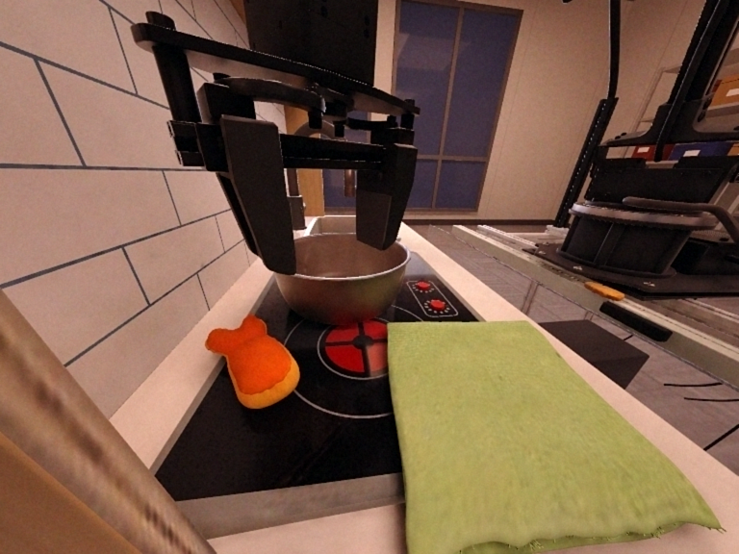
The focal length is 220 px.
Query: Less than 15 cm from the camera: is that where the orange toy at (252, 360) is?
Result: yes
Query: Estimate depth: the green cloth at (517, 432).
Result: 9.3 cm
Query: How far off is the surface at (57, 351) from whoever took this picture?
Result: 8.9 cm
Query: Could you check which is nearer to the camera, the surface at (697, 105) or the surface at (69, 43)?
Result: the surface at (69, 43)
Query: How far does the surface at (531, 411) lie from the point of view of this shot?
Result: 10.2 cm
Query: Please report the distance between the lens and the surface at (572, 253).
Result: 28.9 cm
